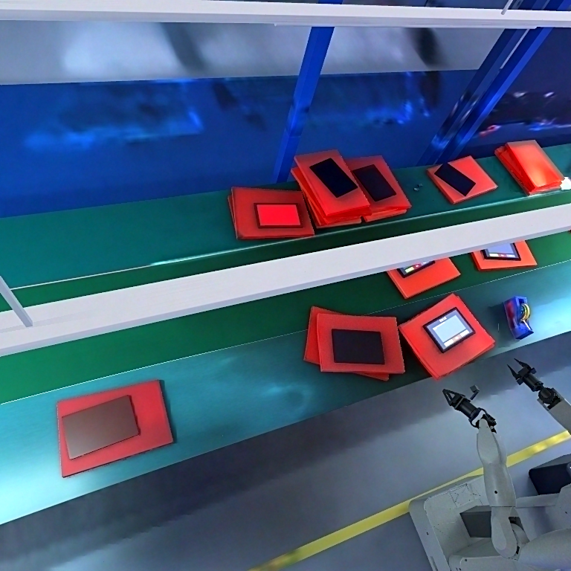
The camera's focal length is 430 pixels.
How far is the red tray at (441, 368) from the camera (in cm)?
205.7
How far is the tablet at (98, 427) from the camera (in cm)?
165.9
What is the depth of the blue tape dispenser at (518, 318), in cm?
225.0
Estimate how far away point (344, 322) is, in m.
2.055
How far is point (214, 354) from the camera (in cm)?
189.2
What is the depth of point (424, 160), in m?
3.463
